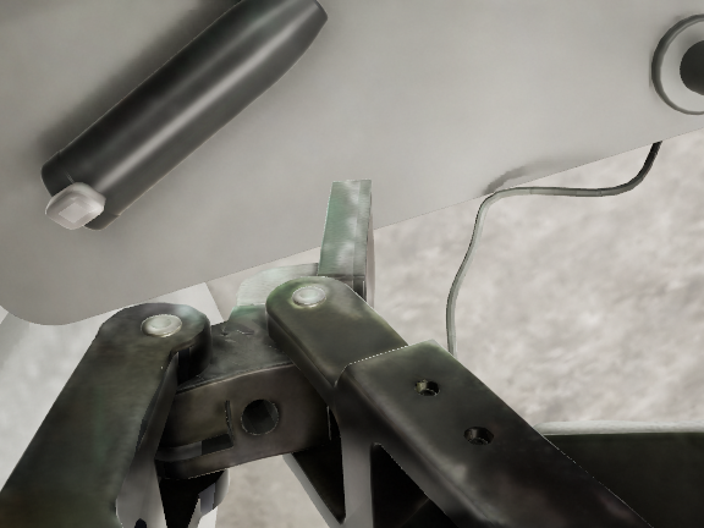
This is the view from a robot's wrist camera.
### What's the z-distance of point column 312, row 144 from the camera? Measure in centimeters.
46.6 cm

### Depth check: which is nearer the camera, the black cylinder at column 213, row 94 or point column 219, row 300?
the black cylinder at column 213, row 94

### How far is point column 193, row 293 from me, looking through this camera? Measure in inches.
49.5 in

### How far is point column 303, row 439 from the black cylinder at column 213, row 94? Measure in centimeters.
31.1 cm

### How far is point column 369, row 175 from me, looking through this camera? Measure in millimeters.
475 mm

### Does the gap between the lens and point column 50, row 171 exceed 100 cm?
nope

